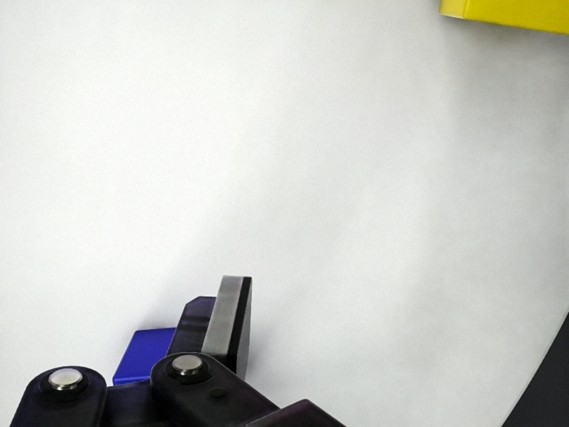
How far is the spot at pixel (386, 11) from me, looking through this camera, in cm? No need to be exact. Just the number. 33
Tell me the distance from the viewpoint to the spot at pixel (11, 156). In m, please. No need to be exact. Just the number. 0.35
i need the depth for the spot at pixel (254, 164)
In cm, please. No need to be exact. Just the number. 35
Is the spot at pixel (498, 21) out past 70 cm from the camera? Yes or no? No.
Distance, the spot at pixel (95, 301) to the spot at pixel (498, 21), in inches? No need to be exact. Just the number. 10
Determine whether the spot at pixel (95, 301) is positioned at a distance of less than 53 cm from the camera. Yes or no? Yes.
